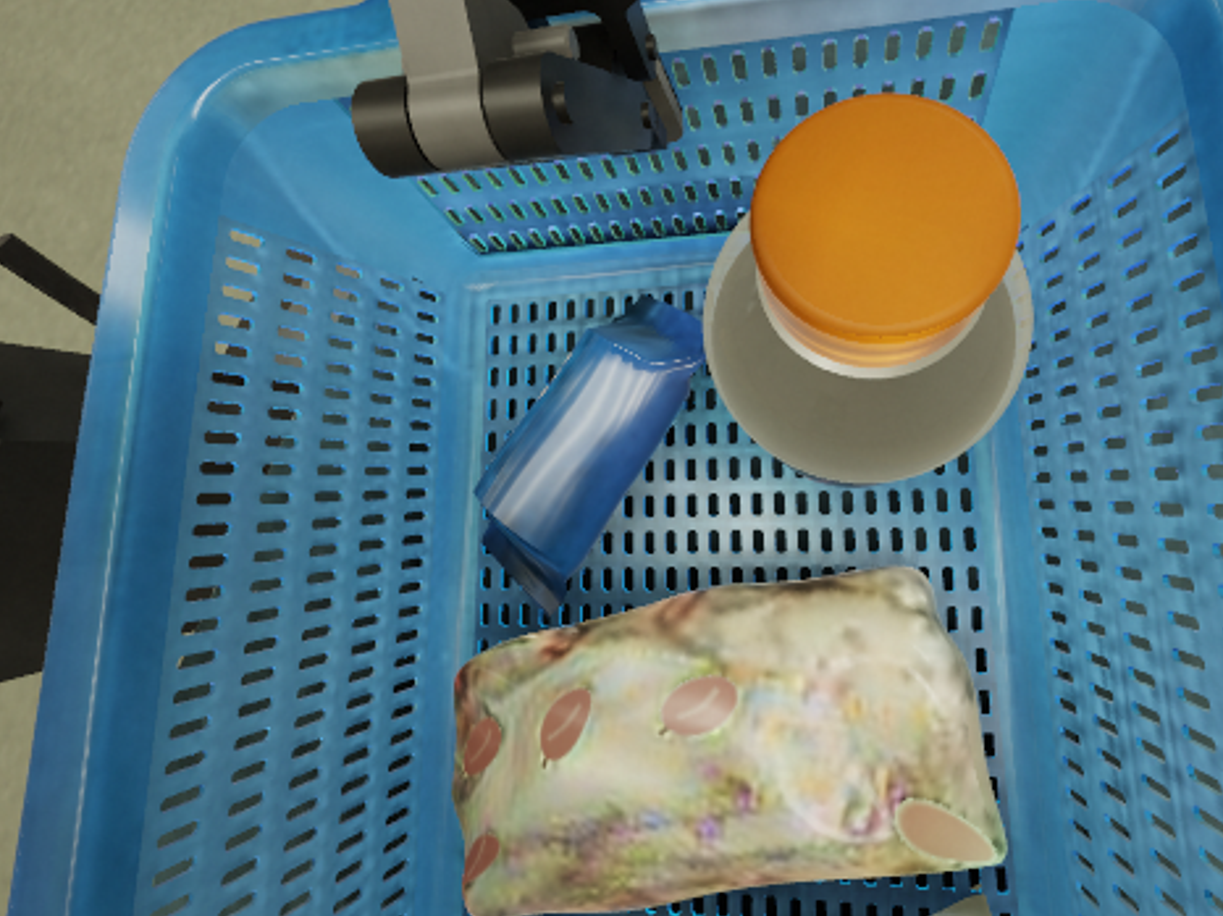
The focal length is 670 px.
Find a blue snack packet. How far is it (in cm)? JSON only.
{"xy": [586, 476], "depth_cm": 20.2}
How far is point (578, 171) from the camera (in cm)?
20.6
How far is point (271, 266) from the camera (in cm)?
18.8
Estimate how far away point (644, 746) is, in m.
0.181
